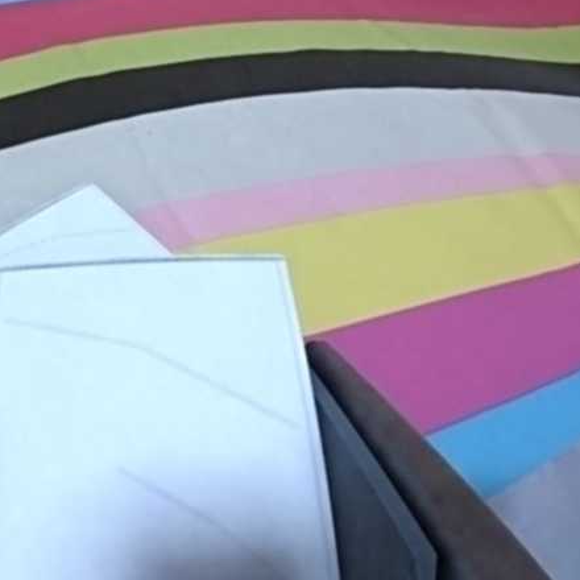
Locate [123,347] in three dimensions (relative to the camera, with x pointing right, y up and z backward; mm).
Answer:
(-19, -6, -61)

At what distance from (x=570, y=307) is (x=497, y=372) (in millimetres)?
60

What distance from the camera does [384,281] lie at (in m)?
0.197

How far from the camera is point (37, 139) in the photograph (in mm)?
214

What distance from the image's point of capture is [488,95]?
0.315 metres

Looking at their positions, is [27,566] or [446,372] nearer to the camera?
[27,566]

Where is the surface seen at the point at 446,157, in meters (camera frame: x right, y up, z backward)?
(0.076, 0.064, -0.256)

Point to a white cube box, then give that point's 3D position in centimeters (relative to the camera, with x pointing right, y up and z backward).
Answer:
[203, 493], at (-0.8, -2.0, -5.3)

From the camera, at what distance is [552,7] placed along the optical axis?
1.429ft

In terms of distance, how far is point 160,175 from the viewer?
206mm

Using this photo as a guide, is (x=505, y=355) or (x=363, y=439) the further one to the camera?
(x=505, y=355)

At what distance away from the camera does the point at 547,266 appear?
0.745ft

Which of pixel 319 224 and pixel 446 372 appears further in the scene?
pixel 319 224

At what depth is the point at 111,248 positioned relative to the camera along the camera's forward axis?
0.139 m

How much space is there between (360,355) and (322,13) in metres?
0.266

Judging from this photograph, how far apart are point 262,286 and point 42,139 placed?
18.5 cm

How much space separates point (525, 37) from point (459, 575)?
1.559ft

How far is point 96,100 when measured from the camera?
23.7 cm
